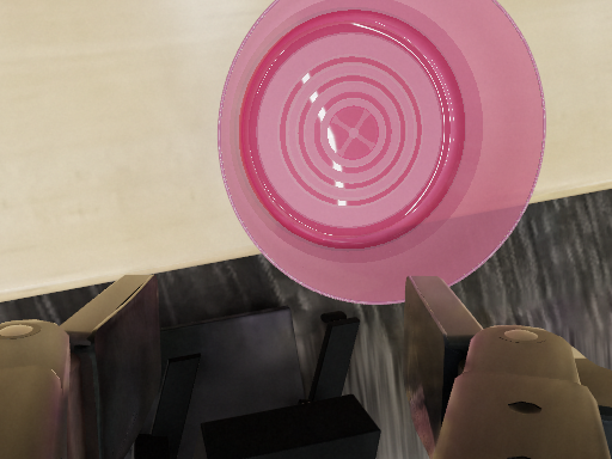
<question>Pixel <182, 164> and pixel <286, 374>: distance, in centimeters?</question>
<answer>around 102.1 centimeters</answer>
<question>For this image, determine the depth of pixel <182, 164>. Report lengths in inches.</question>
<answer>around 10.2 inches</answer>
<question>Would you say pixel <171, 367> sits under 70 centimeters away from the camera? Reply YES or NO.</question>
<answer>NO</answer>
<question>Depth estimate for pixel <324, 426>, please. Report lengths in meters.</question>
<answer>around 0.896 meters</answer>
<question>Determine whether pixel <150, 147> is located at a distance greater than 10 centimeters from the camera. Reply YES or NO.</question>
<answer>YES</answer>
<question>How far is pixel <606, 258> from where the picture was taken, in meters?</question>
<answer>around 1.464 meters</answer>
